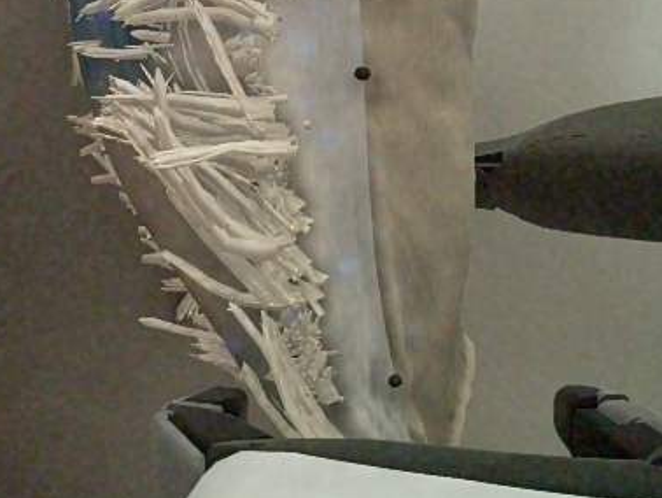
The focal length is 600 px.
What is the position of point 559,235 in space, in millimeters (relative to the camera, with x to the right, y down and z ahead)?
(280, -16, 696)

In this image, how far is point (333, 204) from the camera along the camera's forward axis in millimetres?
152

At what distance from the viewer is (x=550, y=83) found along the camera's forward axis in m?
0.66

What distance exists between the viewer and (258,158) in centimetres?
14.7

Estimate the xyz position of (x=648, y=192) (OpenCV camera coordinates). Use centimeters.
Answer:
(18.4, -3.3, 31.1)

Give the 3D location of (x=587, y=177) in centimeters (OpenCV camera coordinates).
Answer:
(15.9, -4.4, 34.5)

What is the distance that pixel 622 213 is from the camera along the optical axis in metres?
0.34

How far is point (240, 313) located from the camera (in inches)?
5.98

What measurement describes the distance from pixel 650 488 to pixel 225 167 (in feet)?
0.40

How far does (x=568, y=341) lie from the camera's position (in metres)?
0.72

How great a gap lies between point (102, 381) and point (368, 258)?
0.41m

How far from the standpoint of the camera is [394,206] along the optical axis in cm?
16.0

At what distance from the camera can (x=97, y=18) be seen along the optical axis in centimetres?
15.5

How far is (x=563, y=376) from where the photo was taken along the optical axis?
73.0 centimetres
